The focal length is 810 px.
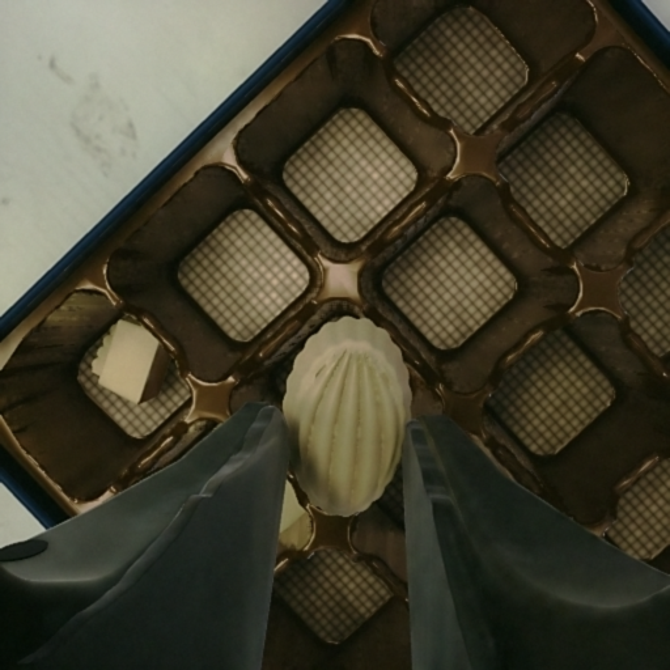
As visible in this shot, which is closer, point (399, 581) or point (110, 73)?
point (399, 581)

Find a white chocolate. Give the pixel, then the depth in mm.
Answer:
(336, 406), 143 mm

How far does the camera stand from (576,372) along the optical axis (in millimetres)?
242

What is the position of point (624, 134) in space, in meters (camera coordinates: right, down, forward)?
(0.080, -0.055, 0.221)

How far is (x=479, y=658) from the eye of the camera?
7.4cm

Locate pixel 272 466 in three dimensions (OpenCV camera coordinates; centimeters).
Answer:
(-1.0, 2.2, 13.3)

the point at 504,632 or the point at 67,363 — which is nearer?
the point at 504,632

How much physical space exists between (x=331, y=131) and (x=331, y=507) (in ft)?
0.426

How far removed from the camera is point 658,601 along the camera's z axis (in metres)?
0.041

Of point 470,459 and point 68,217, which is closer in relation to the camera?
point 470,459

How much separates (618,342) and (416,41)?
0.343ft

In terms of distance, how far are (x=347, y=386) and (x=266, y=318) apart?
0.104 metres

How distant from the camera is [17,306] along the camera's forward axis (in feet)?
0.617

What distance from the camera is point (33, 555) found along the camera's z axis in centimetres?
7.3

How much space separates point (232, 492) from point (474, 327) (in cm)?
15.3

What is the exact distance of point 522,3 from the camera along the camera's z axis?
213 mm

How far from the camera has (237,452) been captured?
0.113 m

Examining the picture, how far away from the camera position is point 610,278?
0.629 ft
